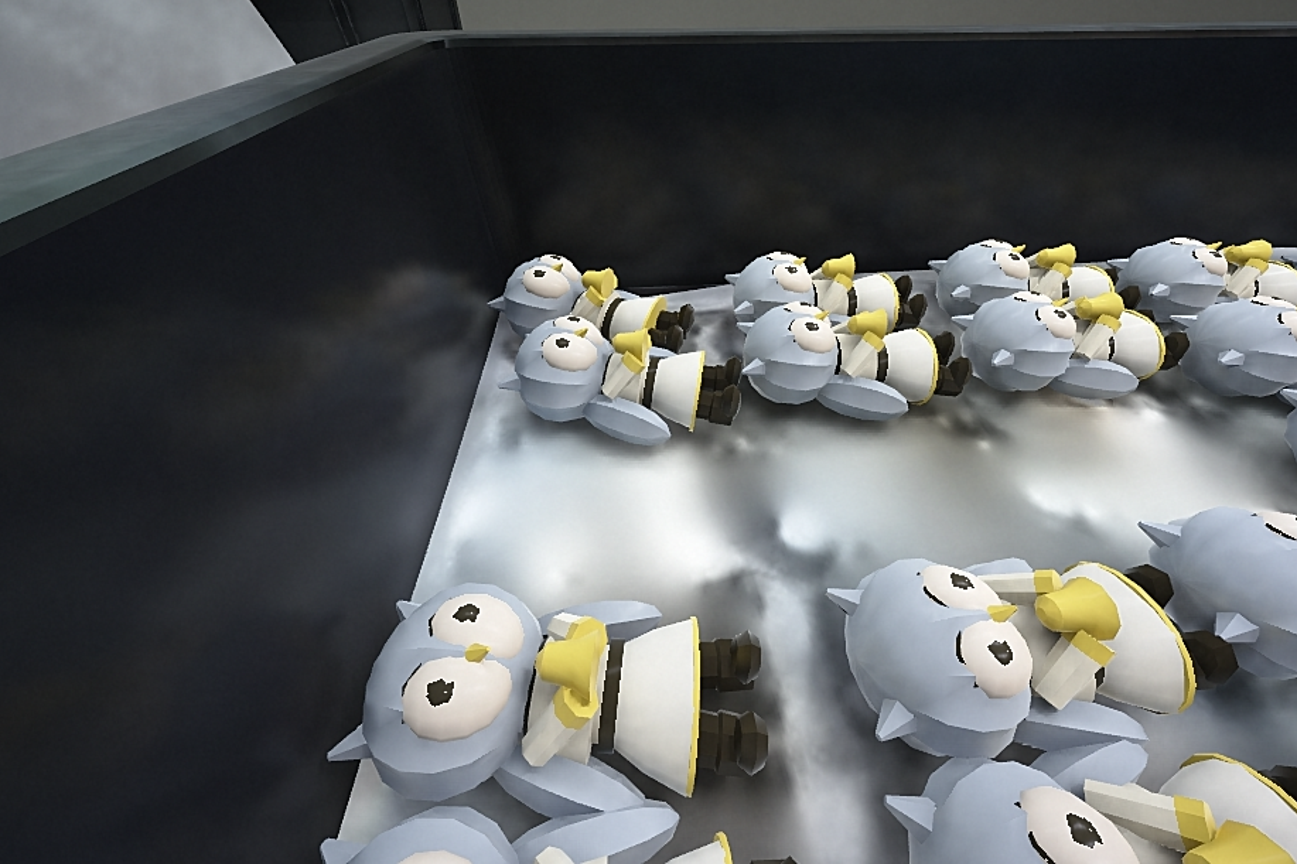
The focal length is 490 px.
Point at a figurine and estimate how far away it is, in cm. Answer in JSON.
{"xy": [955, 644], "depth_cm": 7.0}
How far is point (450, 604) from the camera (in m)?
0.074
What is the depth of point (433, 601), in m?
0.079
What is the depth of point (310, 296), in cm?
7.7
